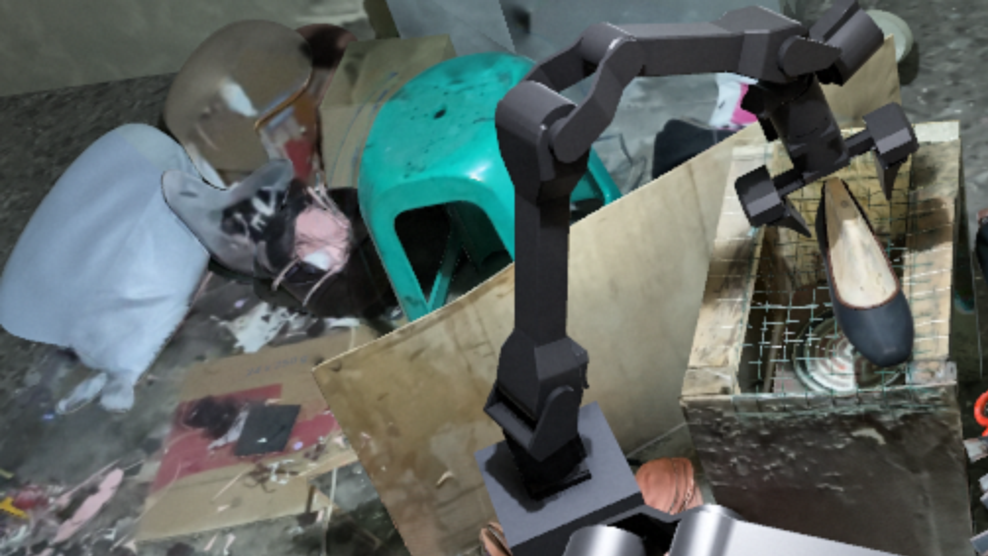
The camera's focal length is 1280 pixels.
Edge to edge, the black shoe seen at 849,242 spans 0.07 m.
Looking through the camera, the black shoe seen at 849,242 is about 1.36 m away.
